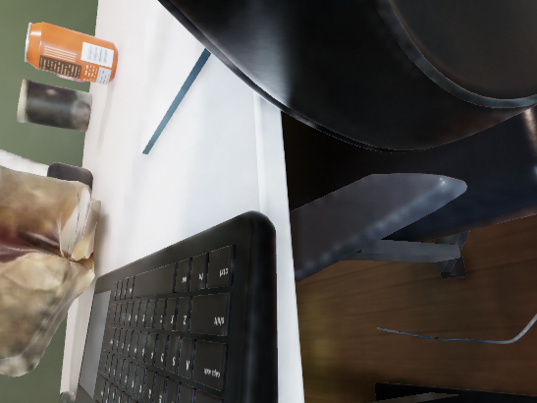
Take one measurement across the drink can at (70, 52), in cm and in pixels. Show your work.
Actual size ≈ 6.4 cm
Opposite edges: (65, 75), (76, 31)
Size in pixels = √((76 − 65)² + (75 − 31)²) = 45 px
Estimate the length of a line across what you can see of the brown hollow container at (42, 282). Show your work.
Actual size ≈ 22.7 cm
Opposite edges: (16, 376), (41, 176)
Size in pixels = √((41 − 16)² + (376 − 176)²) = 202 px
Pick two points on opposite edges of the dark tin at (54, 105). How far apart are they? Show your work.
Actual size ≈ 8.4 cm
Opposite edges: (52, 126), (57, 86)
Size in pixels = √((57 − 52)² + (126 − 86)²) = 40 px
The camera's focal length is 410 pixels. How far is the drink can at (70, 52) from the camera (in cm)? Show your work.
Depth = focal length × actual size / size in pixels = 410 × 6.4 / 45 = 58.3 cm
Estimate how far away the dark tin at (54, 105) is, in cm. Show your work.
Depth = focal length × actual size / size in pixels = 410 × 8.4 / 40 = 86.1 cm
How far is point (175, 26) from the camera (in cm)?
32.4
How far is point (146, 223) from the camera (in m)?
0.352
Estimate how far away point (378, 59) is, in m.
0.162
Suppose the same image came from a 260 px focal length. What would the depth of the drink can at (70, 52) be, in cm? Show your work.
Depth = focal length × actual size / size in pixels = 260 × 6.4 / 45 = 37.0 cm
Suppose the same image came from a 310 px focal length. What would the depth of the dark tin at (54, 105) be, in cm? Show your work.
Depth = focal length × actual size / size in pixels = 310 × 8.4 / 40 = 65.1 cm
